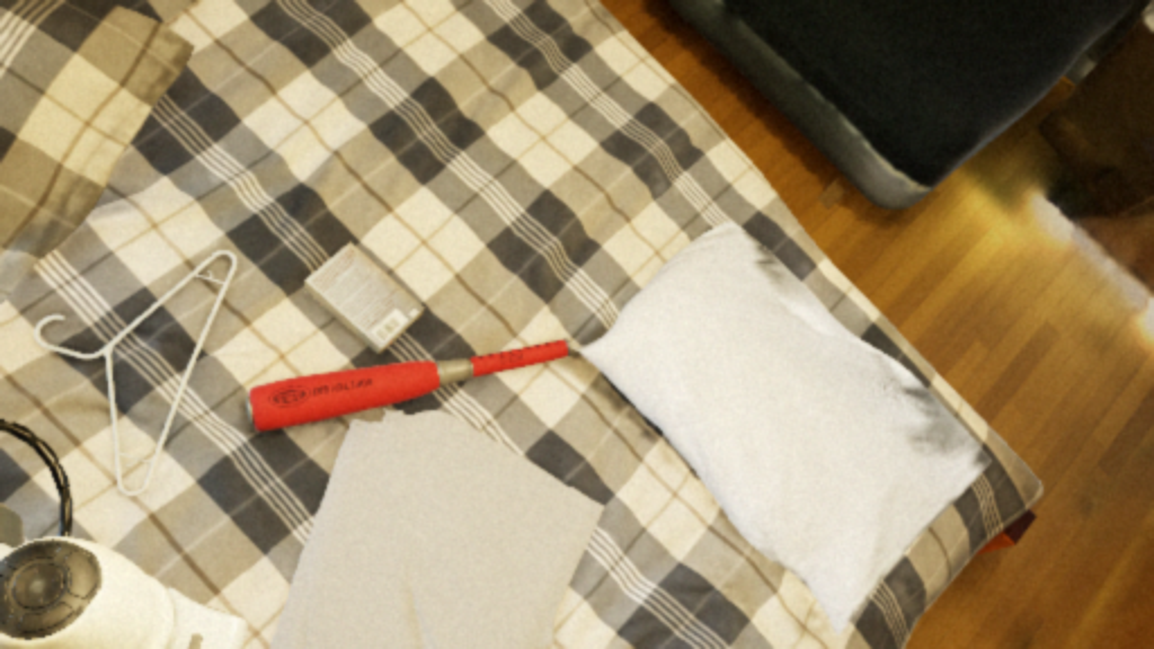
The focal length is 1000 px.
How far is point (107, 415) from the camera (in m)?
1.514
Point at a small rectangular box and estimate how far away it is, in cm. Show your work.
Location: (366, 289)
Edges: (324, 263), (400, 331)
Apparent size = sqrt((400 - 324)^2 + (331 - 263)^2) = 102 px
Real size ≈ 17.2 cm
Distance = focal length * real size / apparent size = 1000 * 17.2 / 102 = 168.6 cm
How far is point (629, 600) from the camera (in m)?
1.591
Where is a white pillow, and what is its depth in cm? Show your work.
Location: (749, 418)
Edges: (656, 275), (912, 543)
Apparent size = sqrt((912 - 656)^2 + (543 - 275)^2) = 371 px
Real size ≈ 62.4 cm
Distance = focal length * real size / apparent size = 1000 * 62.4 / 371 = 168.2 cm
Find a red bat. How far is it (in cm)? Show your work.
Location: (323, 397)
Edges: (248, 410), (571, 346)
Apparent size = sqrt((571 - 248)^2 + (410 - 346)^2) = 329 px
Real size ≈ 53.5 cm
Distance = focal length * real size / apparent size = 1000 * 53.5 / 329 = 162.6 cm
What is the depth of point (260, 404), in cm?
151.8
